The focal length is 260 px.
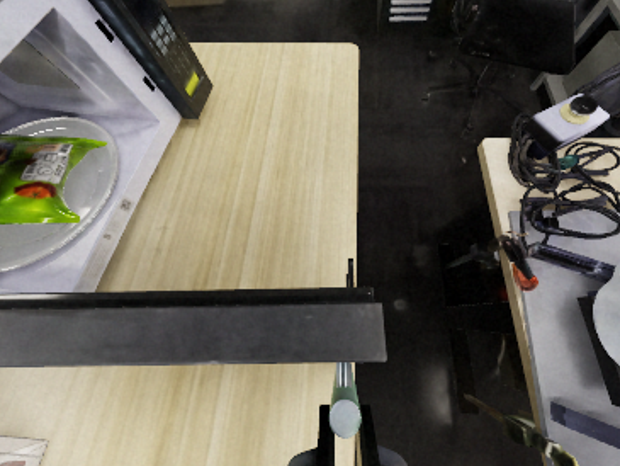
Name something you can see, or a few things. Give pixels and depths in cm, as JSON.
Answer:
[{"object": "green noodle packet", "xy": [36, 184], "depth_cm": 37.0}, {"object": "emergency stop switch", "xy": [580, 107], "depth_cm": 38.8}, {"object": "microwave", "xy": [75, 17], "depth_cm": 28.7}]

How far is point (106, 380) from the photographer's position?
377 millimetres

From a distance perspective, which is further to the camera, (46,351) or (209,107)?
(209,107)

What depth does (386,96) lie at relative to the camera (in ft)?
5.070

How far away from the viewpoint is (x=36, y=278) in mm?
376

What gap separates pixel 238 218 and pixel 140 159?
6.85 inches

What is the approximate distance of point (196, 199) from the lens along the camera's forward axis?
440mm

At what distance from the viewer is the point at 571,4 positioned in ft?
3.230

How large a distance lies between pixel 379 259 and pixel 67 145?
1.137m

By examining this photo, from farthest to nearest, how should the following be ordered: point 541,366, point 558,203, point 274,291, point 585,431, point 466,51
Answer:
point 466,51 → point 558,203 → point 541,366 → point 585,431 → point 274,291

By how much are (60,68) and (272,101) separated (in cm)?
29.5

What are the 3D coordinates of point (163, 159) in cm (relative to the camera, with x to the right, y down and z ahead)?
(-25.1, -13.7, 47.2)

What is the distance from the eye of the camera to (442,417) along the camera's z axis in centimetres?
105.8

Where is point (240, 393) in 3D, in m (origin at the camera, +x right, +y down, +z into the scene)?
(-0.079, 0.189, 0.351)

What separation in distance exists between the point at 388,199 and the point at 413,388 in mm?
845

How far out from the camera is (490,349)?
1.093m

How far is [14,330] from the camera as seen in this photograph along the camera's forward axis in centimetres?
13.6

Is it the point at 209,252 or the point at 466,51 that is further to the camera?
the point at 466,51
